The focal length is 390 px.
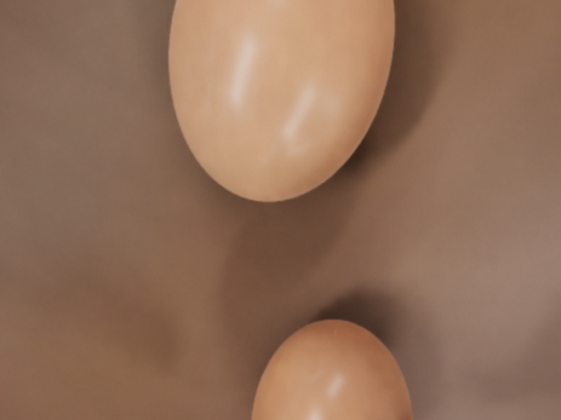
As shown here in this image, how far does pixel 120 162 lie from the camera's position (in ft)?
0.373

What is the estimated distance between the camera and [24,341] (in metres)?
0.137

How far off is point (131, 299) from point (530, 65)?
0.436 feet

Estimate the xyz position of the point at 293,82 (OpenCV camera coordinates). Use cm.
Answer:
(0.2, -2.0, 6.0)

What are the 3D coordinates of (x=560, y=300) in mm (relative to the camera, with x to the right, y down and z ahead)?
(87, 28, 110)

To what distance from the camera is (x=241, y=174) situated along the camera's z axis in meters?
0.071

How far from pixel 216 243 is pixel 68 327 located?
5.7 centimetres

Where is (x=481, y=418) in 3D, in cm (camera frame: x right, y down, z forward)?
(7.0, 7.2, 12.7)

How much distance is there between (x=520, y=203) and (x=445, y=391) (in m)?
0.068

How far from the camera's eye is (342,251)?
0.114m

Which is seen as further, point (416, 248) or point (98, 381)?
point (98, 381)

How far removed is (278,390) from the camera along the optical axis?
0.093m

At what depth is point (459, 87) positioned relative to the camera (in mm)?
95

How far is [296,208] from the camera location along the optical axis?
11.2 cm

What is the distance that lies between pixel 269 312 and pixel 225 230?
30mm

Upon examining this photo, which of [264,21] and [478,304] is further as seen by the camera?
[478,304]

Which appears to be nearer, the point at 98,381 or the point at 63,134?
the point at 63,134

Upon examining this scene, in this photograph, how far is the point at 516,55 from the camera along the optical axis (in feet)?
0.299

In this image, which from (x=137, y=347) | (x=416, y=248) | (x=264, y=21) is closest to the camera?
(x=264, y=21)

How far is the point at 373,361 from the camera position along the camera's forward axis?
0.091 m

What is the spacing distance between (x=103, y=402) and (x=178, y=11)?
131 millimetres

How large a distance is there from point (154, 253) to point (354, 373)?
0.223 ft

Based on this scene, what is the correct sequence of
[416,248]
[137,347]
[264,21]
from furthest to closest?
[137,347] → [416,248] → [264,21]
